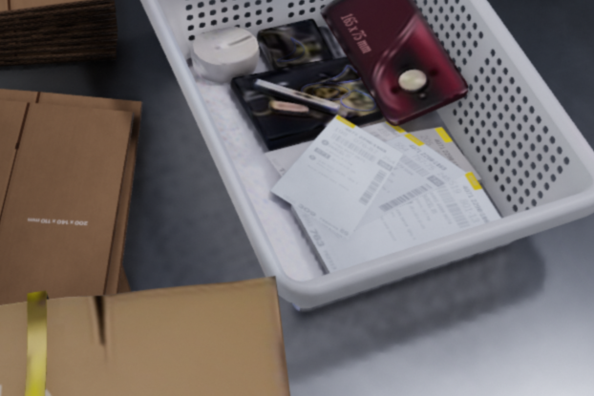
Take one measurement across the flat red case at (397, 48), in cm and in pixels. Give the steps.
Real size ≈ 8.6 cm
Opposite edges: (357, 74), (431, 28)
Size in the image = √((431 - 357)² + (74 - 28)²) = 87 px
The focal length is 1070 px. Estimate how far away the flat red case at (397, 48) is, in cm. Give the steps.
Depth = focal length × real size / size in the image = 1070 × 8.6 / 87 = 105.8 cm
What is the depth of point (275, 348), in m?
0.611
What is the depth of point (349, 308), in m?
0.922
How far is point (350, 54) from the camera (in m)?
1.072
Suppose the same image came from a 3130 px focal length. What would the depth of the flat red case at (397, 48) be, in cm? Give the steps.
Depth = focal length × real size / size in the image = 3130 × 8.6 / 87 = 309.4 cm
